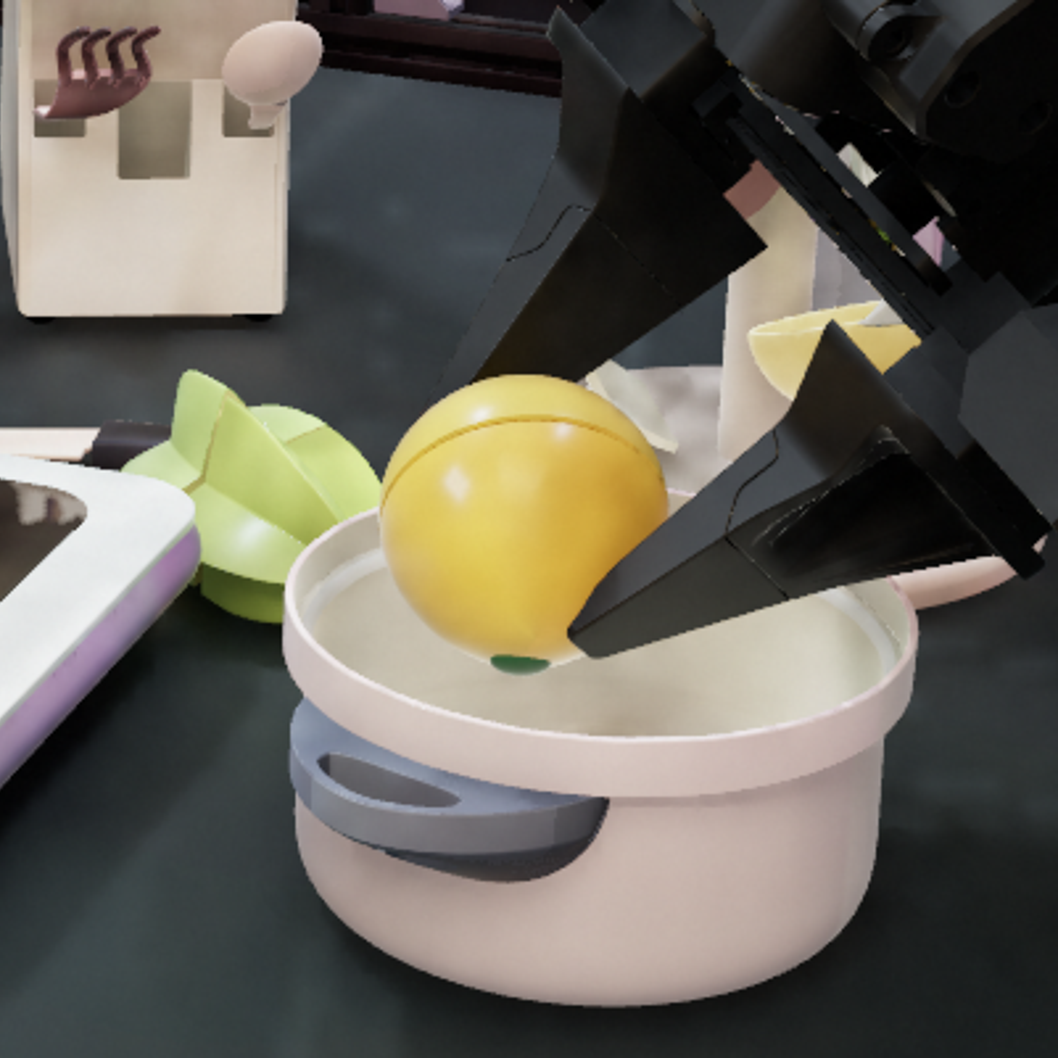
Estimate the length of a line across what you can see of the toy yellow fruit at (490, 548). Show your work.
Actual size ≈ 5.0 cm
Edge pixels: (437, 635), (589, 391)
Size in the image = √((589 - 437)² + (635 - 391)²) = 287 px
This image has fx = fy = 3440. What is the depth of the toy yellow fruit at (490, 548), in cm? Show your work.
Depth = focal length · actual size / size in the image = 3440 · 5.0 / 287 = 59.9 cm
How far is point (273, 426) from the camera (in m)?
0.765
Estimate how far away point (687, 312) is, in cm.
94.0
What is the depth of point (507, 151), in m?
1.067
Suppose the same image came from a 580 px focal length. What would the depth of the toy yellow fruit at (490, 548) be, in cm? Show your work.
Depth = focal length · actual size / size in the image = 580 · 5.0 / 287 = 10.1 cm
